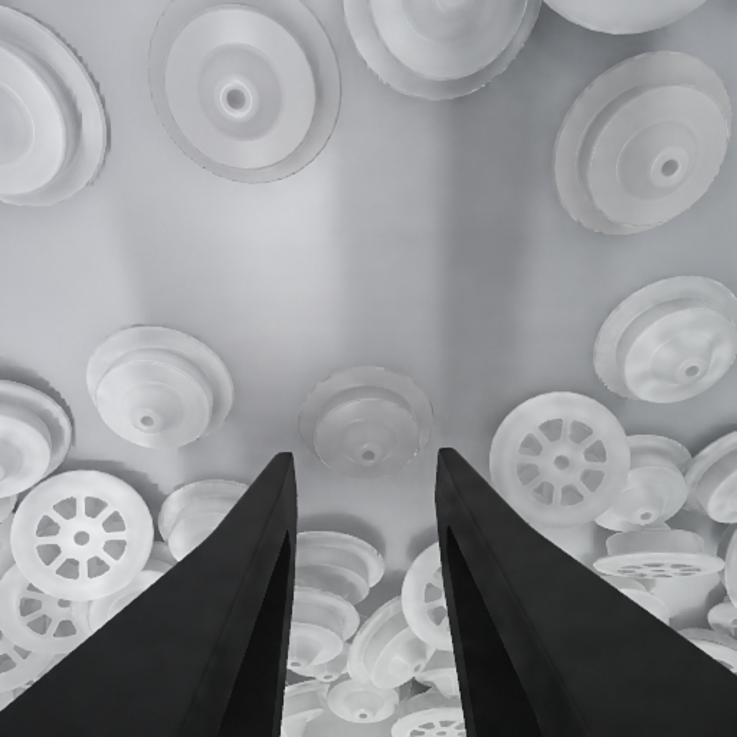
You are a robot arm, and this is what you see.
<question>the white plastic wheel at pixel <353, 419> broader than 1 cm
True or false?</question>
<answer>true</answer>
